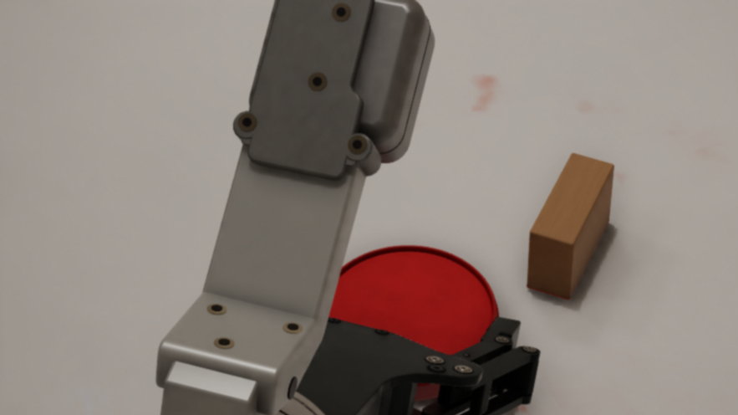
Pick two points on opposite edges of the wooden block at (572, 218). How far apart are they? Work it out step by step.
Physical size ≈ 5.3 cm
Endpoints: (537, 290), (602, 160)
Size in pixels = sqrt((602 - 537)^2 + (290 - 160)^2) = 145 px
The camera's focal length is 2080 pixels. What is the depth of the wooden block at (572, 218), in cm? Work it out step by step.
Distance = focal length * physical size / size in pixels = 2080 * 5.3 / 145 = 76.0 cm
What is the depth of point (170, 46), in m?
0.853
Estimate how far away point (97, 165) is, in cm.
80.6
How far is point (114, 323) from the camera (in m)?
0.751
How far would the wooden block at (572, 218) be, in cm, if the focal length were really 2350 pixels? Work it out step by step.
Distance = focal length * physical size / size in pixels = 2350 * 5.3 / 145 = 85.9 cm
